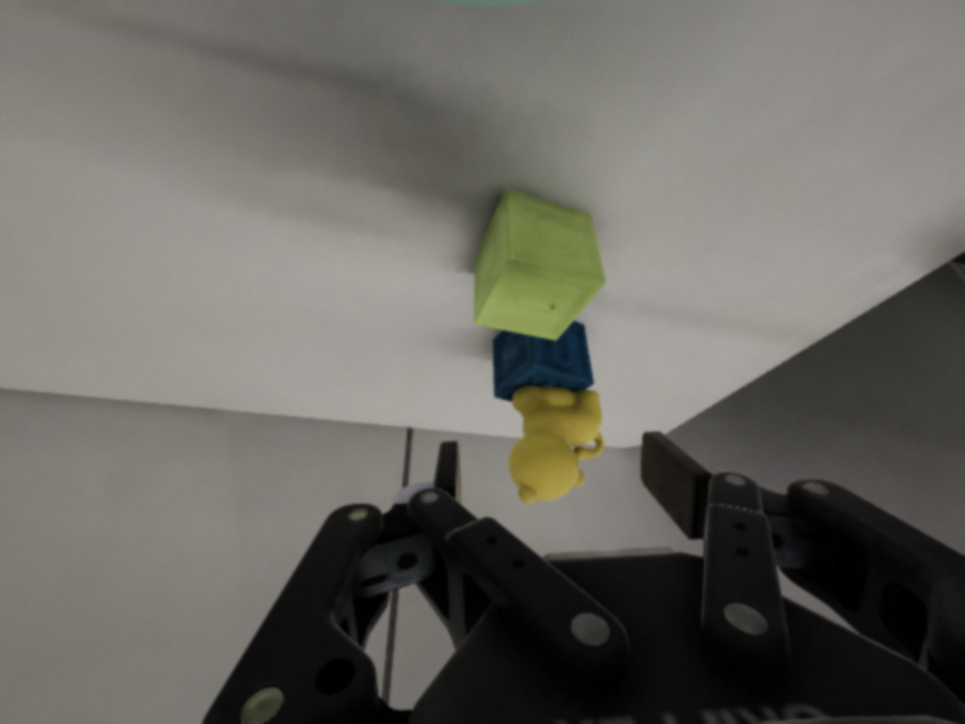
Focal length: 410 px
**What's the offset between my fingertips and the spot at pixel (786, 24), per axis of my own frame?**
Right 95 mm, up 166 mm and forward 30 mm.

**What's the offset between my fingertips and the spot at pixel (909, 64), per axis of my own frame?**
Right 157 mm, up 156 mm and forward 38 mm.

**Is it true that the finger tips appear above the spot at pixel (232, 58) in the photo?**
No.

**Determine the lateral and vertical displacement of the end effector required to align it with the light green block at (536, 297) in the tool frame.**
Right 5 mm and up 56 mm.

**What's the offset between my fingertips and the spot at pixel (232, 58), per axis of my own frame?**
Left 129 mm, up 157 mm and forward 46 mm.

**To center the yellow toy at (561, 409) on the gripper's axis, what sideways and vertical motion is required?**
Right 34 mm and down 26 mm.

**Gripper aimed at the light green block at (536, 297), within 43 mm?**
No.

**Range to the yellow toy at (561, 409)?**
About 289 mm.

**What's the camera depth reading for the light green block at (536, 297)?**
About 219 mm.

